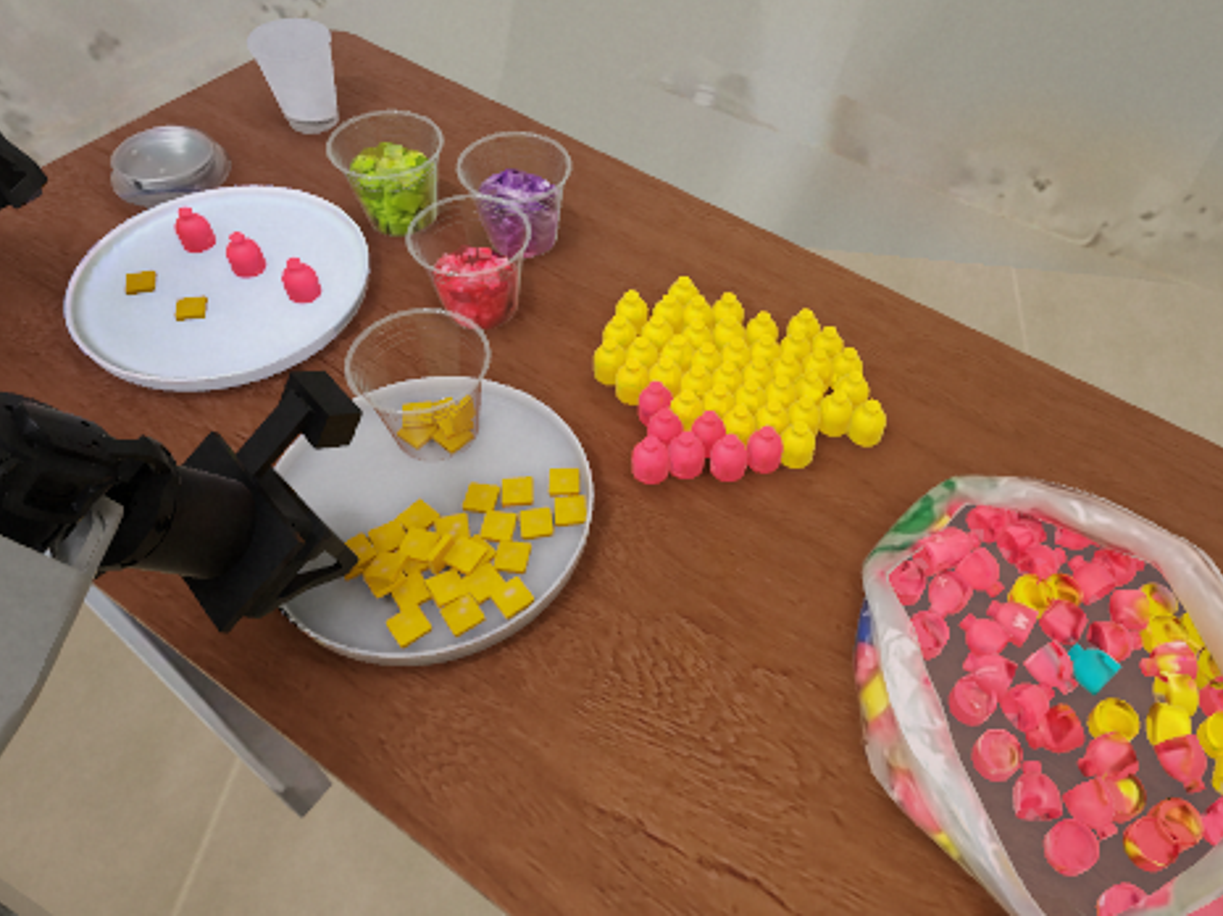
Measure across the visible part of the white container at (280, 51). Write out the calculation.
Physical size ≈ 6.4 cm
Opposite edges: (273, 89), (331, 57)
Apparent size = √((331 − 273)² + (89 − 57)²) = 66 px
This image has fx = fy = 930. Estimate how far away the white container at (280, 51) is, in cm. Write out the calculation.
Distance from the camera = focal length × physical size ÷ apparent size = 930 × 6.4 ÷ 66 = 90.2 cm
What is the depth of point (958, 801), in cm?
54.2
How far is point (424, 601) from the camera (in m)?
0.63
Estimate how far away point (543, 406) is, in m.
0.72
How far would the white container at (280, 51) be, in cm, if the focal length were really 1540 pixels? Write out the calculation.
Distance from the camera = focal length × physical size ÷ apparent size = 1540 × 6.4 ÷ 66 = 149.3 cm
